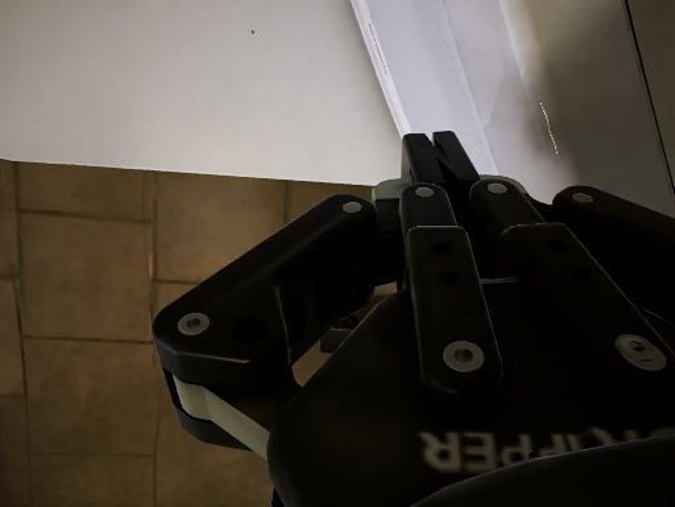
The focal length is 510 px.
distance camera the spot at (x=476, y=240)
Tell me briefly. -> Roughly 128 mm from the viewpoint.
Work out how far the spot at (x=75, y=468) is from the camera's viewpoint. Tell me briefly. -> 1357 mm.
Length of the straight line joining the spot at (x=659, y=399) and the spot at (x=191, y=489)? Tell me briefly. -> Around 1525 mm, point to point.
